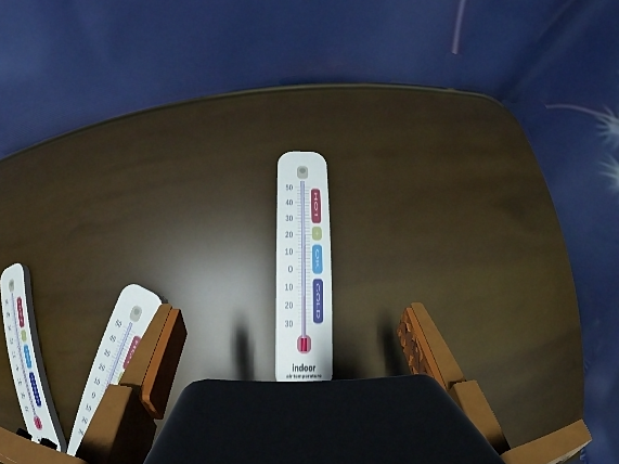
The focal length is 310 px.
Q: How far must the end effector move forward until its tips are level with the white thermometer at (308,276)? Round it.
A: That'd be 7cm.
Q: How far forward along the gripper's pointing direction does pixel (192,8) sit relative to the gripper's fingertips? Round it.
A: Approximately 13cm.
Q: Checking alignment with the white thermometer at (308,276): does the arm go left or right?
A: The answer is right.
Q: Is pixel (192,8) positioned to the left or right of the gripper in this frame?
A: Left.
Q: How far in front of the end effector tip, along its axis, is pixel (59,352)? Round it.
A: About 3cm along the axis.
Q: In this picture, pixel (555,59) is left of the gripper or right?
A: Right!
